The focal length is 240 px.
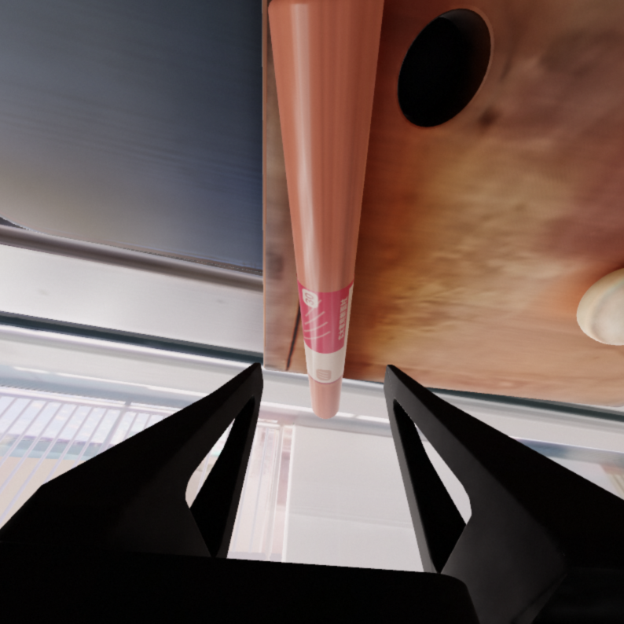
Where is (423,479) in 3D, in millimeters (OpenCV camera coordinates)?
(38, 56, 85)

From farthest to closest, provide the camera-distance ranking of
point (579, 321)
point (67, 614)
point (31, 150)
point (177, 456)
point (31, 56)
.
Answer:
1. point (579, 321)
2. point (31, 150)
3. point (31, 56)
4. point (177, 456)
5. point (67, 614)

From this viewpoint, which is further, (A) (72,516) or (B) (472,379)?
(B) (472,379)

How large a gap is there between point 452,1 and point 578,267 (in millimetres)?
150

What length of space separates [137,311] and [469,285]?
28.2 centimetres

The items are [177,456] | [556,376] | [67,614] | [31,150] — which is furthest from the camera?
[556,376]

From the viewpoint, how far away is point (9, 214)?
0.496 feet

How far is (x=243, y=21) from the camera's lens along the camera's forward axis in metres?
0.089

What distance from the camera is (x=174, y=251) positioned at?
0.557 ft

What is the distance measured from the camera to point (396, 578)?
0.033 metres

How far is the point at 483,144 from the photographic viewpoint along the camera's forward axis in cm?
9.9

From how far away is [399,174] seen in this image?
10.8 cm

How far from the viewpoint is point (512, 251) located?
0.137m

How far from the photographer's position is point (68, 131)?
4.58 inches

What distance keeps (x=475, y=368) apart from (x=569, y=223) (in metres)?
0.149

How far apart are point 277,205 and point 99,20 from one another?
3.74 inches

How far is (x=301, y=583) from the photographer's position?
0.032 metres

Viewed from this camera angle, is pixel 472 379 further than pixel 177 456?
Yes

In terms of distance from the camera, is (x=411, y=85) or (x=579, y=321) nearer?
(x=411, y=85)

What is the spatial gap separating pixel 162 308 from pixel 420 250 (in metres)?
0.225

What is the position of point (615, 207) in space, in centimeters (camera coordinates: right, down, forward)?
(14.4, -5.1, 11.7)

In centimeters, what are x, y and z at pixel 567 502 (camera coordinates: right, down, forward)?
(4.1, 3.0, 4.1)

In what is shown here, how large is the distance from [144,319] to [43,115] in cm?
17.0
